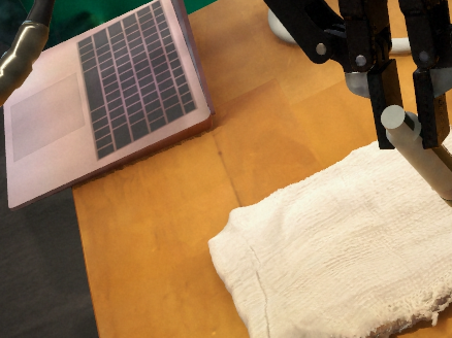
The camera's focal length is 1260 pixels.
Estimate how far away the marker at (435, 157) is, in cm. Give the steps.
Physical size ≈ 1.7 cm
Endpoints: (419, 173), (446, 148)
Apparent size = √((446 − 419)² + (173 − 148)²) = 37 px
Depth = focal length × physical size / apparent size = 1260 × 1.7 / 37 = 57.9 cm
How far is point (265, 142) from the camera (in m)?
1.132
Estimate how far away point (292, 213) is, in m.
0.990
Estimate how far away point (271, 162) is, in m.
1.103
